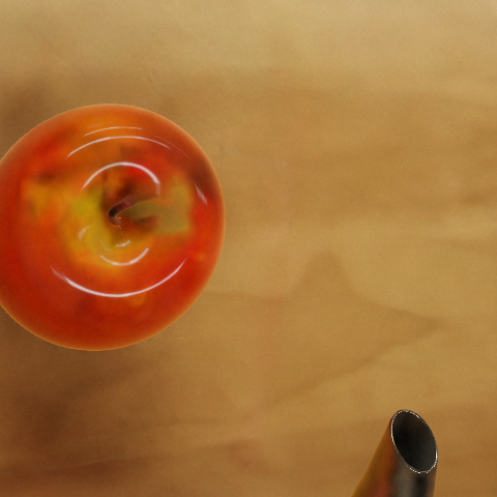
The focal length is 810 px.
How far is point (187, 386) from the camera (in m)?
0.309
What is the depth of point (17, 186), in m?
0.224
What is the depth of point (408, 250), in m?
0.351
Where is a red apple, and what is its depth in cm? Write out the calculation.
Pixel: (129, 222)
Edge pixels: (11, 316), (191, 136)
Apparent span = √((191 - 11)² + (316 - 136)²) = 255 px
Actual span ≈ 7.4 cm
Depth = focal length × actual span / apparent span = 810 × 7.4 / 255 = 23.5 cm
